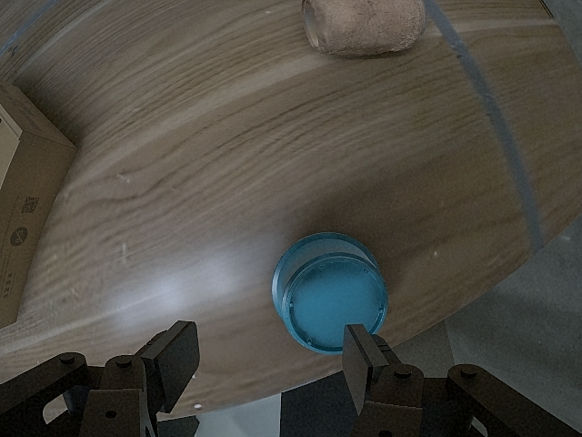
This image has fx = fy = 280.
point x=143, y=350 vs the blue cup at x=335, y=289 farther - The blue cup at x=335, y=289.
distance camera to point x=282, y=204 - 0.187 m.
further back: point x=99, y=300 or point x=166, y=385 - Point x=99, y=300.
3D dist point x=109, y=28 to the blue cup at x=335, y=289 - 0.288 m.
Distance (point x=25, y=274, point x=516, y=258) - 0.447 m.
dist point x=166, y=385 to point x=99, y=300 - 0.162 m.
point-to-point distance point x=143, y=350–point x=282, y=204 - 0.127 m.
